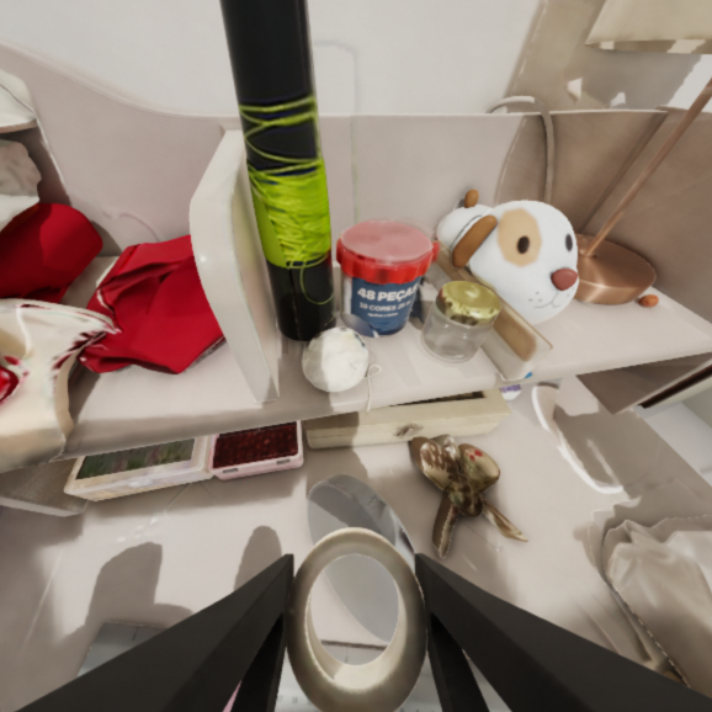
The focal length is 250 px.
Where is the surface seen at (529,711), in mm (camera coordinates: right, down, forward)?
(23, 48, 34)

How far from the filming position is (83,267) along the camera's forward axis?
17.8 cm

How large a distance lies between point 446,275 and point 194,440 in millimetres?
283

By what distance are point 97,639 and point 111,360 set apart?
0.20 metres

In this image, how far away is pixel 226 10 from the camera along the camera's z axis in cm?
8.9

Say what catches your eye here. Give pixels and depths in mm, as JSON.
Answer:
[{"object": "table lamp", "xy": [664, 26], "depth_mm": 145}, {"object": "glossy brown ornament", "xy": [471, 462], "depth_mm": 264}]

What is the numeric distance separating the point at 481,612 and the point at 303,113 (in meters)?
0.17

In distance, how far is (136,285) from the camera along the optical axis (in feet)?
0.56

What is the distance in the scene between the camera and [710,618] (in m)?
0.18

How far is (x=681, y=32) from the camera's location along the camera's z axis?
0.14 metres

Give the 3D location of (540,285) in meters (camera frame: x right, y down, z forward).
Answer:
(0.126, -0.049, 0.183)

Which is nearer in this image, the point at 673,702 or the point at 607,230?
the point at 673,702

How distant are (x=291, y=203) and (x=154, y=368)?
143 millimetres

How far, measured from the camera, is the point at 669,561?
0.664 feet

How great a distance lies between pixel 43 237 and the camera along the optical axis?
15.3 cm

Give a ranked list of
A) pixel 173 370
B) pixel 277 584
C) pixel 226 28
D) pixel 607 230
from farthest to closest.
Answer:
pixel 607 230
pixel 173 370
pixel 226 28
pixel 277 584

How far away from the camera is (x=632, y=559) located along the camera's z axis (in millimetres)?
209

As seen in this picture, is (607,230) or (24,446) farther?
(607,230)
